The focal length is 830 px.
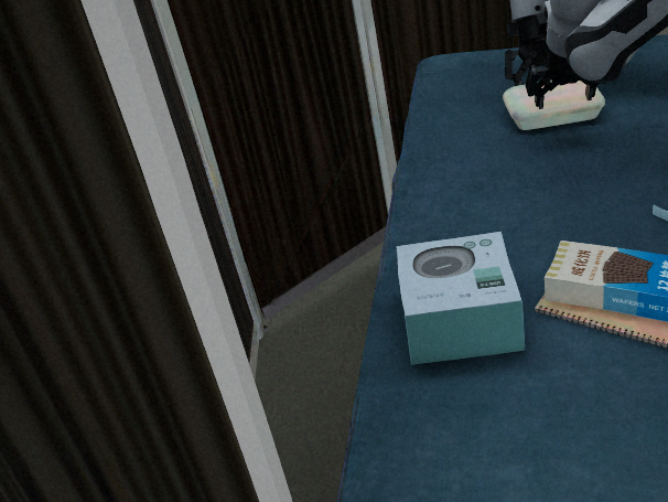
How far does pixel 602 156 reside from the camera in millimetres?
1563

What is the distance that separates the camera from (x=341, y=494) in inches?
41.37

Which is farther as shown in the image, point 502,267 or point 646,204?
point 646,204

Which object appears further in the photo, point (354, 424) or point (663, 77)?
point (663, 77)

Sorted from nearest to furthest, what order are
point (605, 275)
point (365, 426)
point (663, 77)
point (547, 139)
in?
point (365, 426), point (605, 275), point (547, 139), point (663, 77)

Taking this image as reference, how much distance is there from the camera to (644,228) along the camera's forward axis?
137.1cm

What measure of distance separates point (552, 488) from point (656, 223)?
0.565m

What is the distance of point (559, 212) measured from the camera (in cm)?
144.6

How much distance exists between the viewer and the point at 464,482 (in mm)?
1035

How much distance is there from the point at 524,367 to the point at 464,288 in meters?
0.139

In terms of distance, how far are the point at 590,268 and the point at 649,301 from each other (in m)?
0.099

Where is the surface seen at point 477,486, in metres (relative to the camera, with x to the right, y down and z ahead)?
(0.178, 0.290, 1.028)

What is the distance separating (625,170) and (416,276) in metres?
0.536

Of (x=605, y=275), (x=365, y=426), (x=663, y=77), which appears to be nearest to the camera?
(x=365, y=426)

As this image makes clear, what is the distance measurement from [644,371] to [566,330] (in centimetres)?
12.8

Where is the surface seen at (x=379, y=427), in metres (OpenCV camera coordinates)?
(0.062, 0.239, 1.128)

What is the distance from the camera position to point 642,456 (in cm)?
102.3

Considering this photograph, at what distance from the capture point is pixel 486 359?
3.924ft

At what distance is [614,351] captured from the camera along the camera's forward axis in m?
1.167

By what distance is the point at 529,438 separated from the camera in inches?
42.20

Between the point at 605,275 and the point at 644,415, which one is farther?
the point at 605,275

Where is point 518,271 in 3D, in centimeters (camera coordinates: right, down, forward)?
(29.6, 3.4, 133.7)

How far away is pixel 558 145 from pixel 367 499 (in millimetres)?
870
